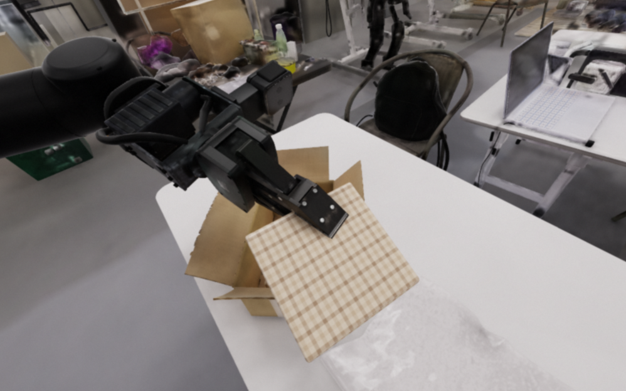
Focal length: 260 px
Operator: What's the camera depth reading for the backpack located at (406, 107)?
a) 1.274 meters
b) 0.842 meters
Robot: a
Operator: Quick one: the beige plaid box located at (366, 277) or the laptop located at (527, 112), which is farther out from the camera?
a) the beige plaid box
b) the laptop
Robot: b
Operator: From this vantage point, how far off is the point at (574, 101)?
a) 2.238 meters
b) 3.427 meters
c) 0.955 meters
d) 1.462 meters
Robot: c
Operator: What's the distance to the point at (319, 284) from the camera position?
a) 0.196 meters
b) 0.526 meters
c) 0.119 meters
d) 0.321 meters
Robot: a
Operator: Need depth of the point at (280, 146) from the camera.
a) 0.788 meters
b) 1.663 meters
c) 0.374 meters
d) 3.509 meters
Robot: a
